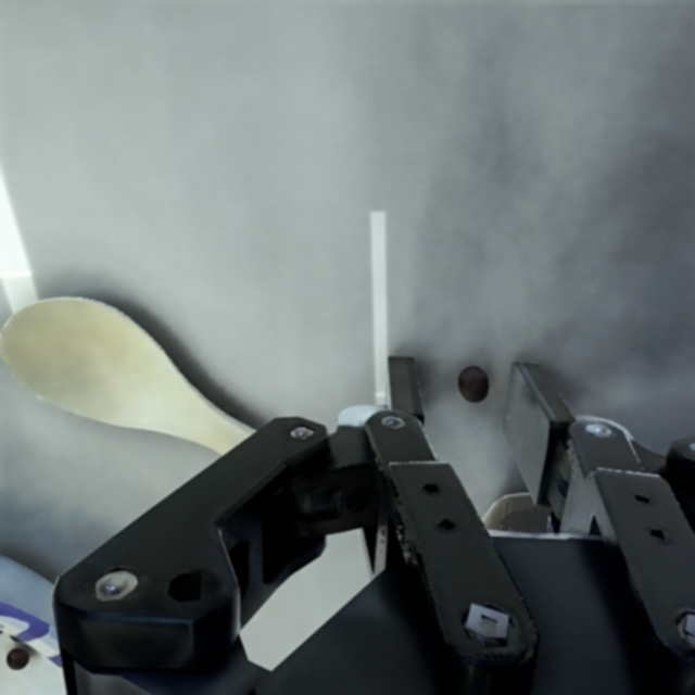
Euclidean pixel [395, 666]–the cream utensil at [135, 383]:
12.0 centimetres
spatial distance the bean at [471, 380] to pixel [98, 365]:
10.2 centimetres
the bean at [471, 380] camera depth:
16.6 centimetres
camera depth of pixel [79, 605]:
7.7 centimetres
pixel [530, 392] farther than pixel [395, 666] by:
7.5 centimetres
